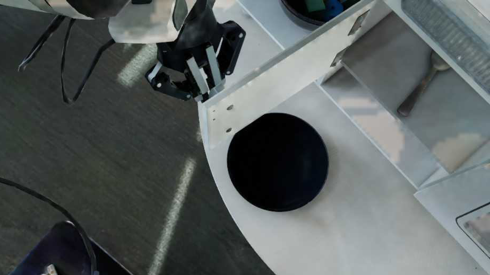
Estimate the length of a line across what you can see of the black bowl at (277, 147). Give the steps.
Real size ~ 17.2 cm
Edges: (237, 191), (320, 135)
Size in pixels = sqrt((320 - 237)**2 + (191 - 135)**2) = 100 px
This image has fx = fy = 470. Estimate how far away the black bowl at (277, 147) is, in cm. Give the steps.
Distance from the camera = focal length * real size / size in pixels = 470 * 17.2 / 100 = 80.8 cm
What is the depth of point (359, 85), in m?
0.81
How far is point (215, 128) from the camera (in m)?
0.59
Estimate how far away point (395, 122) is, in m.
0.80
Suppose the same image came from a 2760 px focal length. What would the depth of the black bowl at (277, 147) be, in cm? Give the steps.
Distance from the camera = focal length * real size / size in pixels = 2760 * 17.2 / 100 = 474.7 cm
